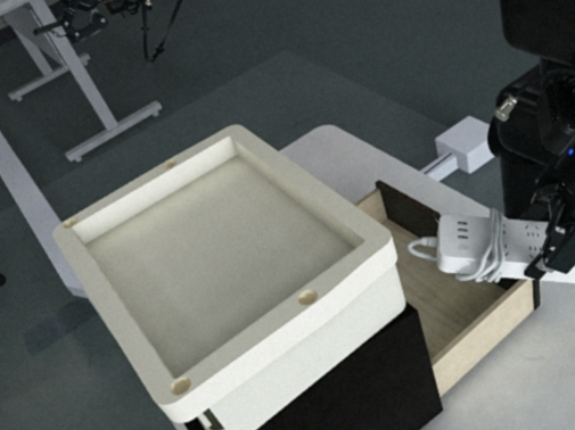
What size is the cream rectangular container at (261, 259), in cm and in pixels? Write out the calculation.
Real size ≈ 26.8 cm
Edge pixels: (123, 349), (356, 206)
Size in the image = √((356 − 123)² + (349 − 206)²) = 273 px
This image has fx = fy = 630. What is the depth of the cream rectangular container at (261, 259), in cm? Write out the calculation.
Distance from the camera = focal length × real size / size in the image = 630 × 26.8 / 273 = 61.8 cm
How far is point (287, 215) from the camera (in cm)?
71.5
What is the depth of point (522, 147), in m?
1.114
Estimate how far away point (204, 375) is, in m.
0.545
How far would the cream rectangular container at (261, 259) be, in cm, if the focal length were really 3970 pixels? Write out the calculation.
Distance from the camera = focal length × real size / size in the image = 3970 × 26.8 / 273 = 389.7 cm
